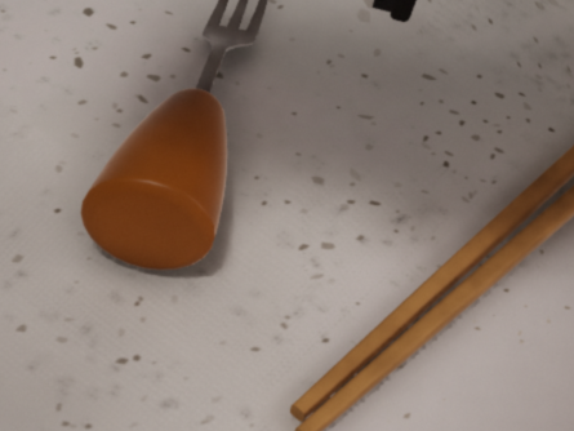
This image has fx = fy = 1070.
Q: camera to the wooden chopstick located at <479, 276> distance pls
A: Approx. 0.295m
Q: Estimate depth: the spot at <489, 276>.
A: Approx. 0.295m
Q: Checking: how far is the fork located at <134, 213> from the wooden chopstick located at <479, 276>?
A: Approx. 0.097m
